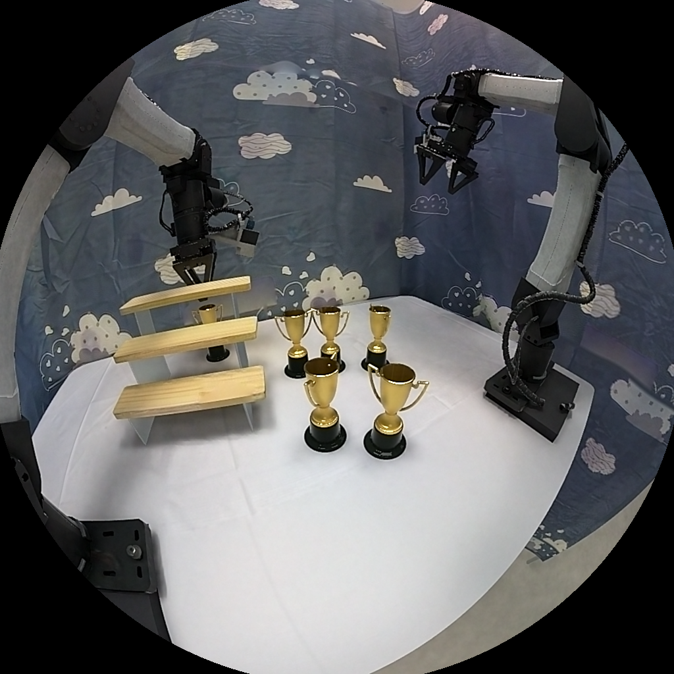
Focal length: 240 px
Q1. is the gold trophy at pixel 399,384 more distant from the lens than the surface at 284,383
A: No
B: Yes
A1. A: No

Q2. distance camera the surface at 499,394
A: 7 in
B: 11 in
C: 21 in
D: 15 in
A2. B: 11 in

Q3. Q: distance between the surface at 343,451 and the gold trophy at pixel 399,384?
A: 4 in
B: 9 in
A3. A: 4 in

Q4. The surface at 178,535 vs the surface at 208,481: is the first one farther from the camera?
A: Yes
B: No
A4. B: No

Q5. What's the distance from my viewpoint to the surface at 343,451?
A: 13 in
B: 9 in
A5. B: 9 in

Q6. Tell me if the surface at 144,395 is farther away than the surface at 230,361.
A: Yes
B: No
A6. B: No

